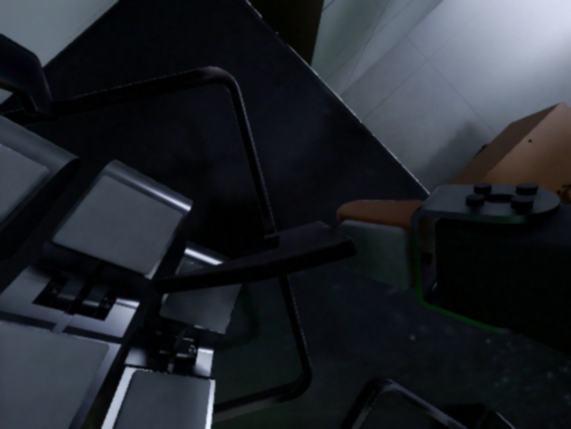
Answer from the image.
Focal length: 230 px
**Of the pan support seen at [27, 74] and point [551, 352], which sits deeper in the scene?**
point [551, 352]

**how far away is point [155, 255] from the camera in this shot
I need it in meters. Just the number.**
0.075

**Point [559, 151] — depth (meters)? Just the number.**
0.708

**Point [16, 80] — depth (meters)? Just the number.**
0.094

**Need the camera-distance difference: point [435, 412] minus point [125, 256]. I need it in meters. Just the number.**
0.107

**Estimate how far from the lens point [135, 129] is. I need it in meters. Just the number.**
0.182

